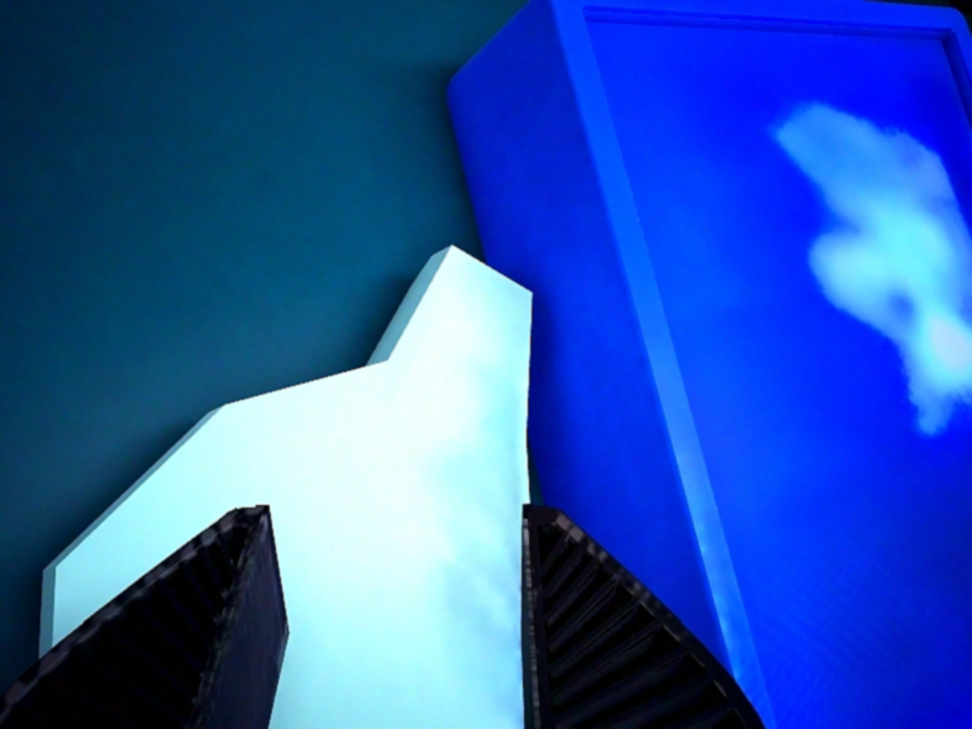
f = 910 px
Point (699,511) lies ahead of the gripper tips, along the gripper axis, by 8.2 centimetres.
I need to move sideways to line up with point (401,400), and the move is 1.0 centimetres to the left.
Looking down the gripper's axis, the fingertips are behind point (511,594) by 7.0 centimetres.
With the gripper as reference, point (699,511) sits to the right.
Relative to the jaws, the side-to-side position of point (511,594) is 1.9 centimetres to the right.
